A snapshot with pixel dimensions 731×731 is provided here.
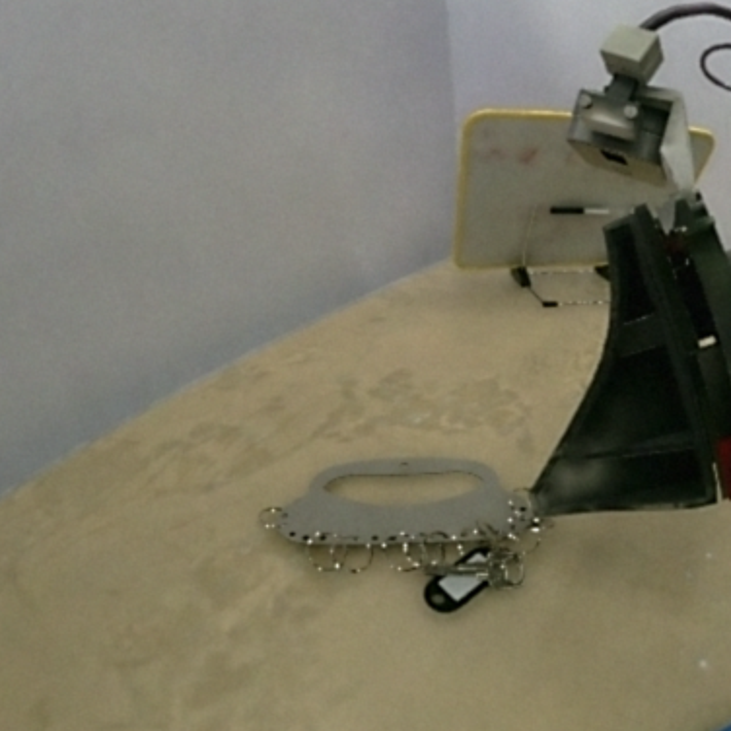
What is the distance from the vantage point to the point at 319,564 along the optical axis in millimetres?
231

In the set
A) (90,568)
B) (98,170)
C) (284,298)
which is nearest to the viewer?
(90,568)

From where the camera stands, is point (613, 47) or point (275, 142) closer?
point (613, 47)

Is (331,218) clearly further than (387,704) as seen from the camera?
Yes

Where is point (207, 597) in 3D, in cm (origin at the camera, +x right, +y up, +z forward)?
(-9.0, -12.6, 21.4)

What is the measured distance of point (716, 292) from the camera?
9.6cm

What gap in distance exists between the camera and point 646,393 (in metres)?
0.136

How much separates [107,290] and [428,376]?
33.4 cm

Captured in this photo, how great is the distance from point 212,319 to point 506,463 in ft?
1.239

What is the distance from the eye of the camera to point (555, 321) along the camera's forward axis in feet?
1.643

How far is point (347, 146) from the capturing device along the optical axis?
0.619m

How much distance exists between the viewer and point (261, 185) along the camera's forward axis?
52.3 cm

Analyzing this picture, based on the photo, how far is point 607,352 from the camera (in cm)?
13.3

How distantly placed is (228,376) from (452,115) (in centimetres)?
70.8

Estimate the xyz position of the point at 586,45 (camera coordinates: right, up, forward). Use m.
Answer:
(0.376, 0.581, 0.592)

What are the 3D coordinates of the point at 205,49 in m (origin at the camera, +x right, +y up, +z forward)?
(-0.195, 0.354, 0.404)

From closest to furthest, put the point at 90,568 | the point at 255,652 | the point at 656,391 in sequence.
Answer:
the point at 656,391 → the point at 255,652 → the point at 90,568

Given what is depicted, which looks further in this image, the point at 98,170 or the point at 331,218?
the point at 331,218

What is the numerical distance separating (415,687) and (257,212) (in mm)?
518

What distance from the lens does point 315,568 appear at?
0.751ft

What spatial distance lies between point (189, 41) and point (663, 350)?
20.99 inches

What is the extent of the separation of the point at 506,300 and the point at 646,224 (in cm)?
48.5

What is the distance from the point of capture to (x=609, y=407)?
14.7 centimetres
